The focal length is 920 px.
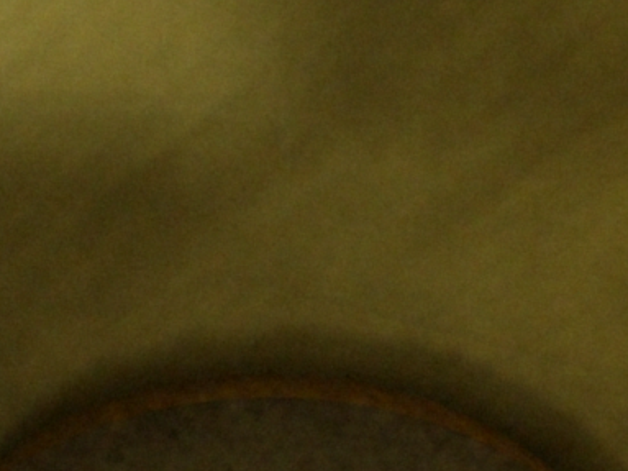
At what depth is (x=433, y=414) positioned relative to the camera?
10.6cm

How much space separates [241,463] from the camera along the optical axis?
104 mm

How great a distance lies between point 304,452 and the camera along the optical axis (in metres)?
0.104

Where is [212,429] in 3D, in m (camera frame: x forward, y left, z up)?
(0.102, 0.011, -0.022)

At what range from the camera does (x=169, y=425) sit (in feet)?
0.332

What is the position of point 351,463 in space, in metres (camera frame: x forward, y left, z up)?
(0.105, -0.004, -0.026)

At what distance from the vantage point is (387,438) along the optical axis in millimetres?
104

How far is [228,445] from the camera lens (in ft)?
0.337

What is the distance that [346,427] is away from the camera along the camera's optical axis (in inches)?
4.05

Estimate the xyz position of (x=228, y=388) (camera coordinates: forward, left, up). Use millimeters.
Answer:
(102, 10, -17)

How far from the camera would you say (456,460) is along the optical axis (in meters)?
0.106

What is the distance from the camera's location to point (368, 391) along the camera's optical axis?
0.105 metres
